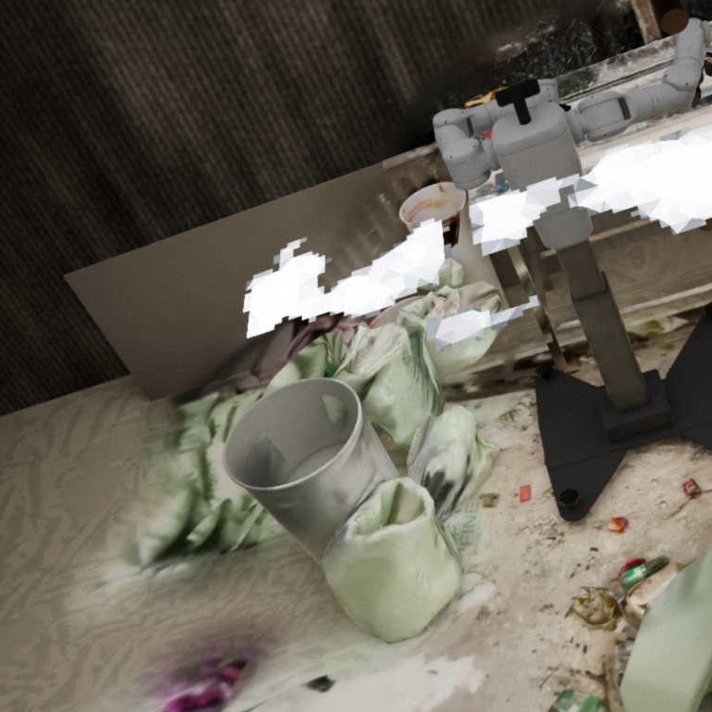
Looking at this photo, is the crumpled brown wrapper at pixel (597, 600) or the point at (414, 319) farther from where the picture was taken? Reply in plain English. Answer: I think the point at (414, 319).
Camera-to-grey plastic bucket at pixel (278, 460) range? Reply in plain English. Answer: I'd say 14.7 feet.
how far away is the light green sack at pixel (389, 562) from the camera in this shot
Reply in plain English. Answer: 13.1 feet or so.
I want to know how far the crumpled green sack at pixel (452, 452) is from the camera. Reply in plain English. Answer: It's roughly 14.3 feet from the lens.
